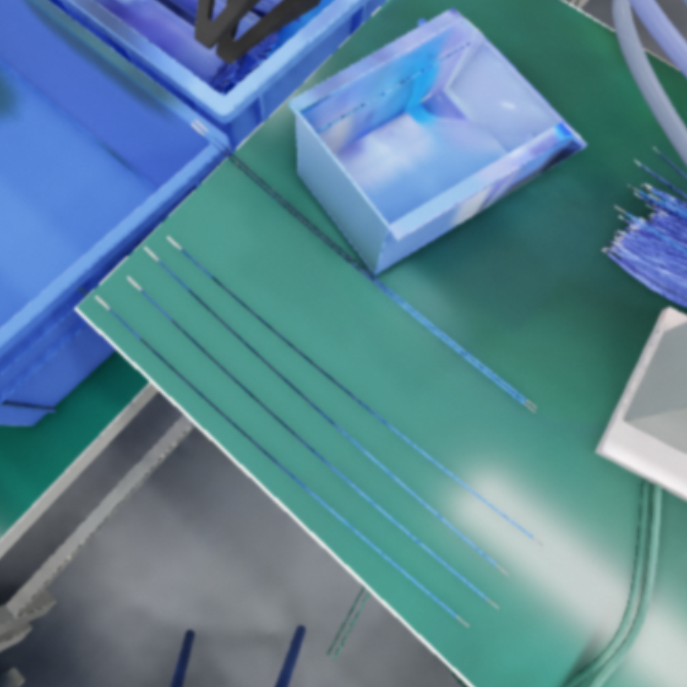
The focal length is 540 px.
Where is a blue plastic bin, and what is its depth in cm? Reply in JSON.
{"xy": [450, 108], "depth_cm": 46.7}
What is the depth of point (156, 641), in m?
1.15
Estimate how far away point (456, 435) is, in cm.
40.3
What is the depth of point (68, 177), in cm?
79.7
